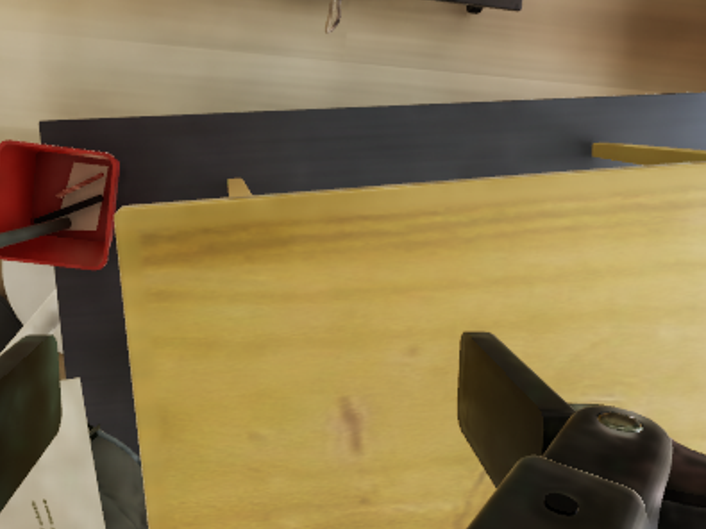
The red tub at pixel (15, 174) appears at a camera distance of 609 mm.
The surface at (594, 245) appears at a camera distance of 256 mm.
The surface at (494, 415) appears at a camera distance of 109 mm.
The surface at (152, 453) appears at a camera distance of 233 mm.
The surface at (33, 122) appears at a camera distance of 1007 mm.
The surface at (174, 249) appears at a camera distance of 215 mm.
